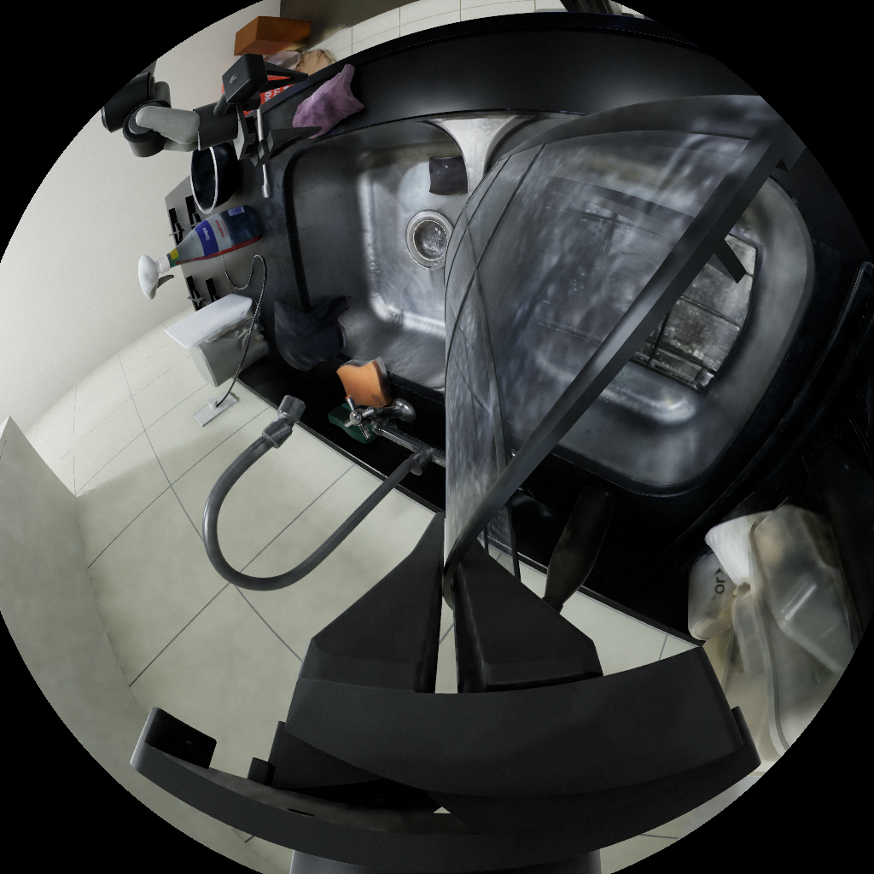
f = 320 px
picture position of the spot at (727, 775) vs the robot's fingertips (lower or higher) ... lower
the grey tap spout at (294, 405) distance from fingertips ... 22.1 cm
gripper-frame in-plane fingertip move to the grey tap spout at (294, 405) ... 14.0 cm to the left, then 1.8 cm down
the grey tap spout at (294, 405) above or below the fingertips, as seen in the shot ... above
